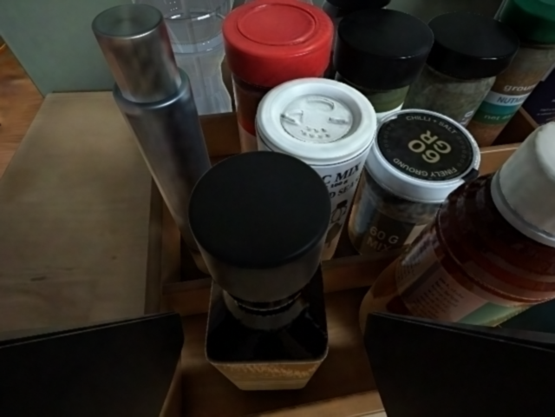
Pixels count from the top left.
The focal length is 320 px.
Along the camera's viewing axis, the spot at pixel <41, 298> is 211 mm out.
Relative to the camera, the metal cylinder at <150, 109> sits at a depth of 101 mm.
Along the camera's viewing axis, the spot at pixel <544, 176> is 74 mm out.
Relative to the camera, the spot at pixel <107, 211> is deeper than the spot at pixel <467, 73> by 76 mm.
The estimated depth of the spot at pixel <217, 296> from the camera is 102 mm.
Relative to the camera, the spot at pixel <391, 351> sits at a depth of 75 mm.
